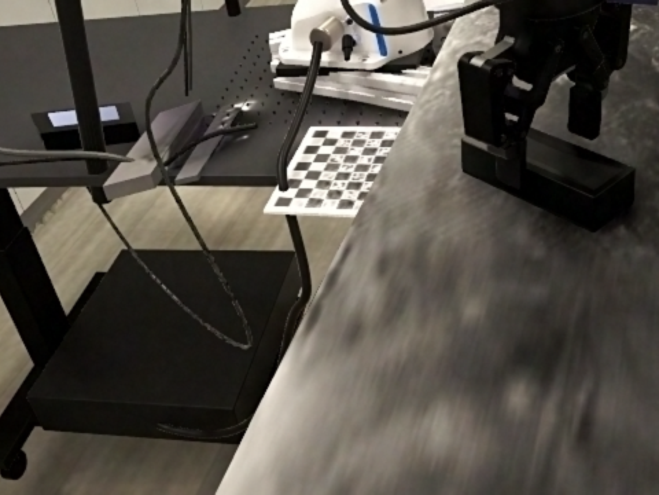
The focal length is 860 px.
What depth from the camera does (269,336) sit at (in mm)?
1702

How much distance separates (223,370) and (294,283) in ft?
1.081

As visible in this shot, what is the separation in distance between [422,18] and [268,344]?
0.751 metres

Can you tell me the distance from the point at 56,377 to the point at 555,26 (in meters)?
1.347

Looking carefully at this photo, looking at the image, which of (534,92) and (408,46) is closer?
(534,92)

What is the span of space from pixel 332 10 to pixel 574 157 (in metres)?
0.656

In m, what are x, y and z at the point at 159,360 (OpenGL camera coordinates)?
(-0.325, -0.217, -1.640)

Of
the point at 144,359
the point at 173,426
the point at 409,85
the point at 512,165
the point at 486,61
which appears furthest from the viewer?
the point at 144,359

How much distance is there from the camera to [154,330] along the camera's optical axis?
1.715 m

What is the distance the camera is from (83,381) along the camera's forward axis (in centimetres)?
162.5

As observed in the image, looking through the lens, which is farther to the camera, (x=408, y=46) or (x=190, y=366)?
(x=190, y=366)

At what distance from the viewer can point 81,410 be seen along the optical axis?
1.605 meters

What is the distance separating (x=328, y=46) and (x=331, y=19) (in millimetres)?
39

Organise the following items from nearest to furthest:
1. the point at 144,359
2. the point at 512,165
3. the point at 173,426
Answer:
the point at 512,165, the point at 173,426, the point at 144,359

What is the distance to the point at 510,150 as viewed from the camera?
0.567 metres

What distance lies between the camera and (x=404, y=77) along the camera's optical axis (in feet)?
3.825

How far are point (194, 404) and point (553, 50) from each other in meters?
1.139

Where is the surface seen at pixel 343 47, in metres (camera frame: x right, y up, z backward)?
(0.019, 0.268, -1.157)

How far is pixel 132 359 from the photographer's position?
5.429 feet

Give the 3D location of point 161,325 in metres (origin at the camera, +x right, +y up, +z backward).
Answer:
(-0.339, -0.156, -1.726)

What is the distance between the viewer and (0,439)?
1670 mm

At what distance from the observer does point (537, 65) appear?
1.786 ft
